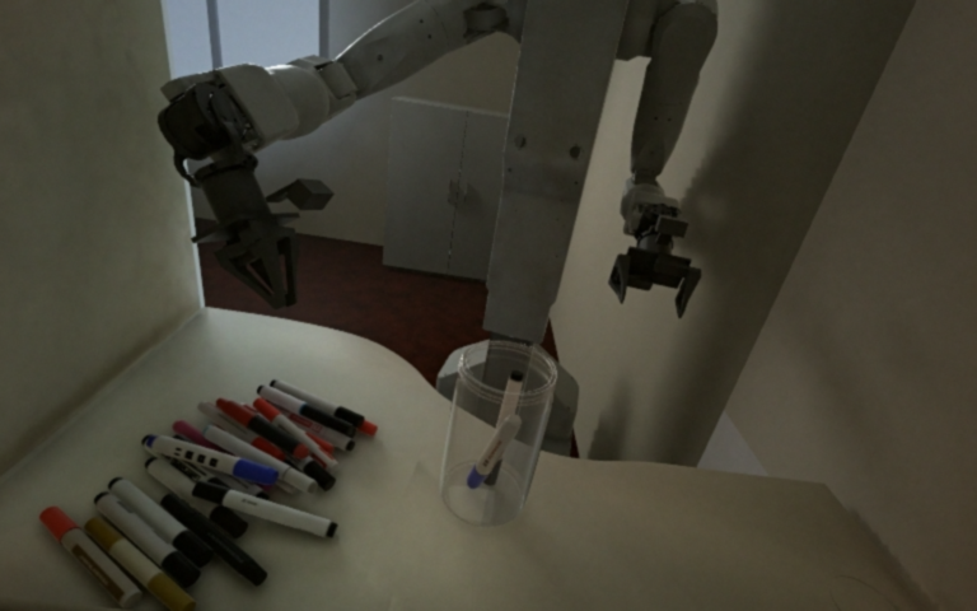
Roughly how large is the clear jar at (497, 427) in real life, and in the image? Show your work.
Physical size ≈ 19.1 cm
Endpoints: (481, 528), (512, 342)
Size in the image = √((512 − 481)² + (528 − 342)²) = 189 px
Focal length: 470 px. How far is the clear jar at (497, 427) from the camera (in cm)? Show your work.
Distance = focal length × physical size ÷ size in the image = 470 × 19.1 ÷ 189 = 47.5 cm
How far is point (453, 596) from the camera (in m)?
0.416
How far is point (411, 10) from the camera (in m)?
0.932
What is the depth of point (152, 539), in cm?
40.5
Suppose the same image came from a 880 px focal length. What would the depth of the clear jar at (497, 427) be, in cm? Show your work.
Distance = focal length × physical size ÷ size in the image = 880 × 19.1 ÷ 189 = 88.9 cm
